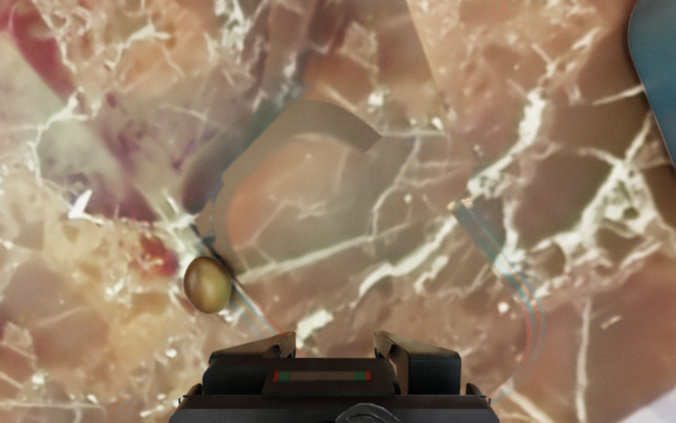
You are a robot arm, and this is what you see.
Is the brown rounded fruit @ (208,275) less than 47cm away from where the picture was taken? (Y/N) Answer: Y
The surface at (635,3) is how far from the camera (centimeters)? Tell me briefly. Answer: 22.6cm or so.
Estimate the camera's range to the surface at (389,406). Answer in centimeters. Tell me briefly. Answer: Looks like 10.2cm.
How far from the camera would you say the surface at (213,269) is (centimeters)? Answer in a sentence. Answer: I'd say 24.8cm.
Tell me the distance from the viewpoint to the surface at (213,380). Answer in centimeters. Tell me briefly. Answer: Approximately 12.2cm.
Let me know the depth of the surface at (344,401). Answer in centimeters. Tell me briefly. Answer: Looks like 10.5cm.
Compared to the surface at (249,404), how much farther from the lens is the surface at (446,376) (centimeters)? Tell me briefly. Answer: Close to 2.5cm.
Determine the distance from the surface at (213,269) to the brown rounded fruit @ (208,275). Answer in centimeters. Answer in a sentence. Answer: That's roughly 0.6cm.
